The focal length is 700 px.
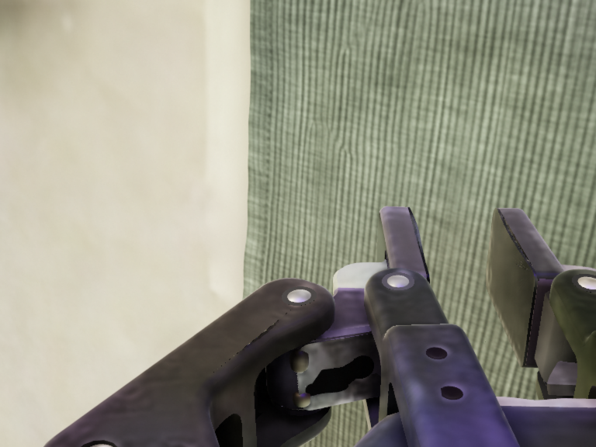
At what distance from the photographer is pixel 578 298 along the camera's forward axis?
0.396 ft

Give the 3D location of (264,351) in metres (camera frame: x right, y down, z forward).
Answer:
(-0.005, 0.020, 0.110)

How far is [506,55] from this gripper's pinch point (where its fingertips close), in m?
0.078

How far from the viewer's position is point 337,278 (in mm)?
139

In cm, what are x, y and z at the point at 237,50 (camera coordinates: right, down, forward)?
(-2.5, -7.1, 28.6)

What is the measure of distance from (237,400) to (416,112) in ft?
0.527

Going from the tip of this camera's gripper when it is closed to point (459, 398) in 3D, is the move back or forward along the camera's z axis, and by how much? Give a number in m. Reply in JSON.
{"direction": "back", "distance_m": 0.083}

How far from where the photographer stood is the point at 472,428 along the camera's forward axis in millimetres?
84

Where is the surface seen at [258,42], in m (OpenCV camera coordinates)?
(-0.015, -0.071, 0.273)

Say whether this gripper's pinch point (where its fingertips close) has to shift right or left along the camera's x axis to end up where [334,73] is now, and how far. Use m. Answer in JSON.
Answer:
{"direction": "left", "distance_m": 0.023}

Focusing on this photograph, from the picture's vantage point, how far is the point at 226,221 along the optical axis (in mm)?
321

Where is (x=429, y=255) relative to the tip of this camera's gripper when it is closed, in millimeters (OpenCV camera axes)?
(11, 7, 85)

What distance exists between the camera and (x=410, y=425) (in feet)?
0.285

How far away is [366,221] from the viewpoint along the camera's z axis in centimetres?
27.0

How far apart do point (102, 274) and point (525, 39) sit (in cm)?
27.0

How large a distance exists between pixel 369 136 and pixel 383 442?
0.177 m

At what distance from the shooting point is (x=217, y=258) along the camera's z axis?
33.3 centimetres

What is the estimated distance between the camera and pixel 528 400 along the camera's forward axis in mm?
100

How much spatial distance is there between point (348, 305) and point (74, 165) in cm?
28.6

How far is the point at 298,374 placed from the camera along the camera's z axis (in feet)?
0.399

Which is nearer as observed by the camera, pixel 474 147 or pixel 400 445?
pixel 400 445

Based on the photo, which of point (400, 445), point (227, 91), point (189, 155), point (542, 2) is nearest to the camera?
point (400, 445)

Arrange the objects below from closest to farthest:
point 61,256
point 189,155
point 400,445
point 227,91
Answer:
point 400,445 → point 227,91 → point 189,155 → point 61,256

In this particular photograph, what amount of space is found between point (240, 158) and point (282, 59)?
5.3cm

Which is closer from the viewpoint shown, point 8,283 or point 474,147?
point 474,147

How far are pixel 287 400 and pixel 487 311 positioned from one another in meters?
0.143

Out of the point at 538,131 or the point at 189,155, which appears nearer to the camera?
the point at 538,131
